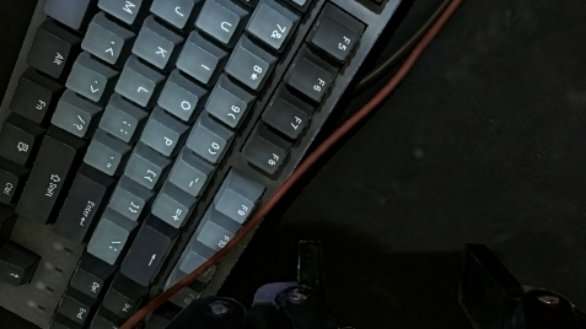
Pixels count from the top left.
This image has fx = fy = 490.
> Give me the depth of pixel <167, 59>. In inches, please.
8.1 inches
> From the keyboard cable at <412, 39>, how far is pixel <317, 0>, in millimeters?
50 millimeters
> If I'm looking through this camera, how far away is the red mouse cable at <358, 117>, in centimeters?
22.5 centimeters
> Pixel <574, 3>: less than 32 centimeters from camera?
Yes
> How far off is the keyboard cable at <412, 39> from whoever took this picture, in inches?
8.6 inches
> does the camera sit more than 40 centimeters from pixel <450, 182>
No
